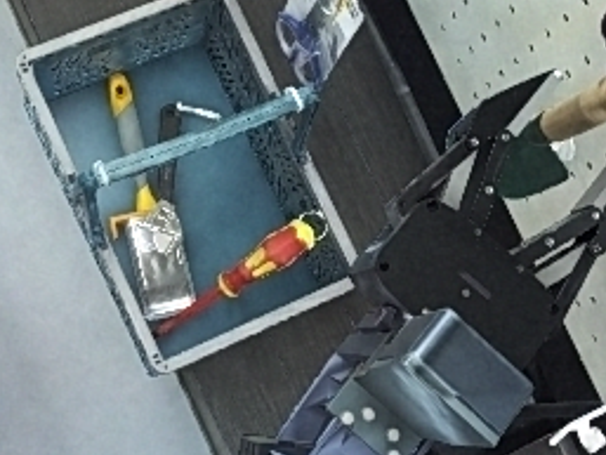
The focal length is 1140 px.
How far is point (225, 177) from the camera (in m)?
1.130
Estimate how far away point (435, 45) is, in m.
0.901
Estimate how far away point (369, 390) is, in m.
0.451
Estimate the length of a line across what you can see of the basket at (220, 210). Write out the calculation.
Physical size ≈ 29.8 cm
Opposite edges: (129, 11), (273, 325)
Size in pixels = √((273 - 129)² + (325 - 11)²) = 345 px
